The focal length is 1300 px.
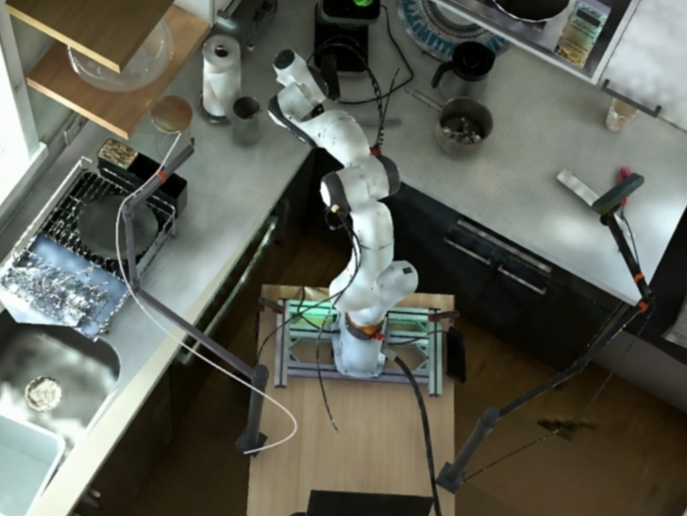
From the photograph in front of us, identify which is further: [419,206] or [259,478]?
[419,206]

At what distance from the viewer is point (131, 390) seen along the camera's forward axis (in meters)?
3.66

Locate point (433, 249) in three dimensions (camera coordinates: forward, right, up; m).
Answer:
(4.378, 0.305, 0.027)

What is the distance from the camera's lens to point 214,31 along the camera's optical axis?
403.3cm

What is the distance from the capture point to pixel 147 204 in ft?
12.56

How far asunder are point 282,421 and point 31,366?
0.77 m

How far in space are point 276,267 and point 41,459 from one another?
123.3 centimetres

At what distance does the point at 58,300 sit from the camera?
12.074ft

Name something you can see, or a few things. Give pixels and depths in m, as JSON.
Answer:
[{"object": "cabinet door", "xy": [546, 317], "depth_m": 4.362}, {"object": "steel saucepan", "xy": [478, 111], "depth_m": 4.077}, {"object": "dish rack", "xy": [88, 295], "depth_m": 3.670}]

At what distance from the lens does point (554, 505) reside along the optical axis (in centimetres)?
459.1

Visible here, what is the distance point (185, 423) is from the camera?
180.21 inches

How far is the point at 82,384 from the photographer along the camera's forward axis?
3883 millimetres

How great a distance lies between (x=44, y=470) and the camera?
376.4cm

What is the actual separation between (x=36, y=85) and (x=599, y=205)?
60.11 inches

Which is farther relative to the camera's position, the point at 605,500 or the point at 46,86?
the point at 605,500

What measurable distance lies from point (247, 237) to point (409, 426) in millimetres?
744

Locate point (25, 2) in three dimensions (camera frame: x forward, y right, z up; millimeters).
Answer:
(3109, -765, 613)
